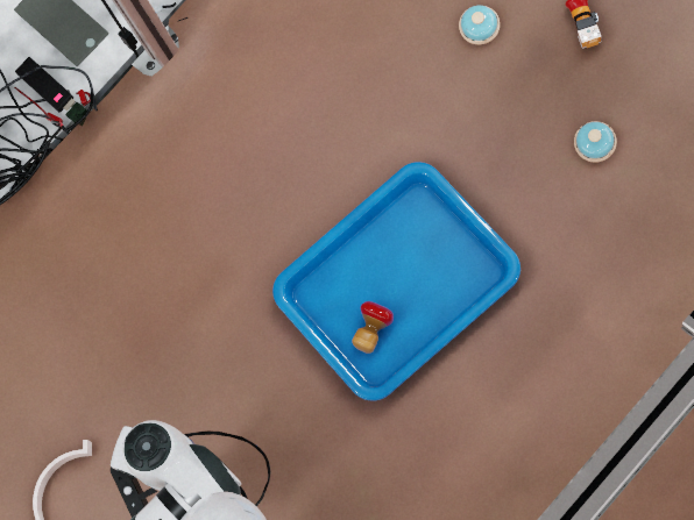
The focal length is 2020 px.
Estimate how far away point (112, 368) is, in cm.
328.2
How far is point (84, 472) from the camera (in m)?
3.241
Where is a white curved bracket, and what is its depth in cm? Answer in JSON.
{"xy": [80, 453], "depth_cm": 322.1}
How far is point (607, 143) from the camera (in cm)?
320.7
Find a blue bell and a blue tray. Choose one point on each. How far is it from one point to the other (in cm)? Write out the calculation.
Blue bell: at (482, 20), depth ~ 329.4 cm
Blue tray: at (457, 261), depth ~ 322.4 cm
Difference across the image ~ 39.4 cm
Depth difference = 329.4 - 322.4 = 7.0 cm
Distance = sqrt(difference across the image**2 + depth difference**2) = sqrt(39.4**2 + 7.0**2) = 40.0 cm
